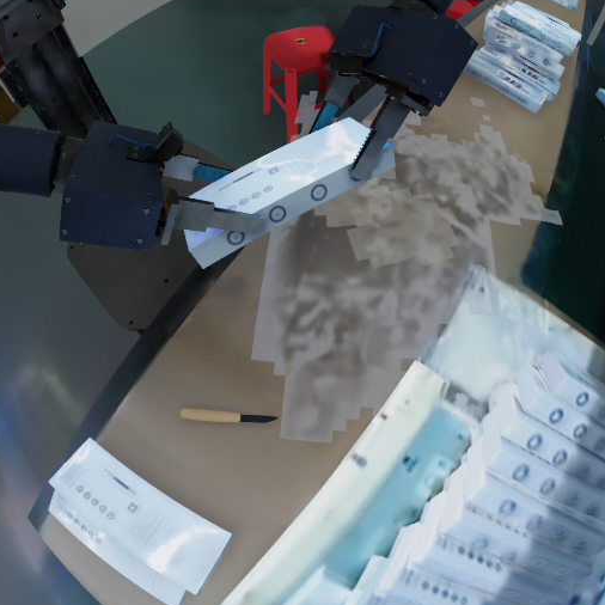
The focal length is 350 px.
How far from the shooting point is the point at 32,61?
0.434m

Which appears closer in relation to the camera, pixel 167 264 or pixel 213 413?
pixel 213 413

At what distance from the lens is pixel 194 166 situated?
33.7cm

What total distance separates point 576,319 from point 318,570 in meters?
0.497

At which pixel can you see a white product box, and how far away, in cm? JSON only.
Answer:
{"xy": [141, 529], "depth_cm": 30.9}

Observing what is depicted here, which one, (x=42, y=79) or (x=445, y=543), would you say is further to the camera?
(x=42, y=79)

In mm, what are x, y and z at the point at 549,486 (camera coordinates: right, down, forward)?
(257, 206, 269)

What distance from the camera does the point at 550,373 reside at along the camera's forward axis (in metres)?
0.337

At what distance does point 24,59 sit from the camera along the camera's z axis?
1.359 ft

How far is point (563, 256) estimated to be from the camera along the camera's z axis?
1.457 feet

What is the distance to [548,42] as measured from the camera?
534mm

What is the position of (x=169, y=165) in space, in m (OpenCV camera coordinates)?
(-0.142, -0.139, 0.324)

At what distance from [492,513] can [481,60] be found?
0.868 meters

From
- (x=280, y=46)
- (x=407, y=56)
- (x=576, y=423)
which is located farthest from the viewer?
(x=280, y=46)

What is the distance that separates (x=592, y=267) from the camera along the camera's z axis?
0.433 meters

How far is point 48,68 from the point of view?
18.04 inches

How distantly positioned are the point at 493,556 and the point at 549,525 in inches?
2.68

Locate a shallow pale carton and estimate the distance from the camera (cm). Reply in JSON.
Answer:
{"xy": [520, 338], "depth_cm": 40.0}

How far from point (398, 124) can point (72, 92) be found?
74.7 centimetres
